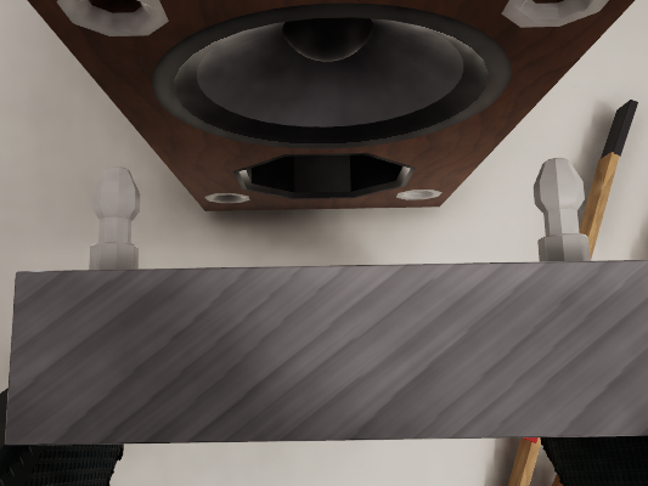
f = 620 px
How far does the speaker grille at pixel column 331, row 354 lie from the point of view of this shot?
a: 0.04 metres
b: 0.07 metres
c: 0.03 metres
-> b: 0.07 metres
How far does point column 101, row 3 lie from the point of view of this shot?
a: 0.09 metres
b: 0.05 metres
-> a: 0.09 metres
How far does point column 376, row 458 lie from the point of view of this shot?
a: 0.21 metres
b: 0.11 metres
-> a: 0.21 metres
How far does point column 483, row 184 lie from the point of view of this shot?
a: 0.38 metres
b: 0.22 metres
-> b: 0.22 metres
How far does point column 306, row 259 lie from the point of view of this shot?
a: 0.22 metres
b: 0.47 metres
-> a: 0.22 metres
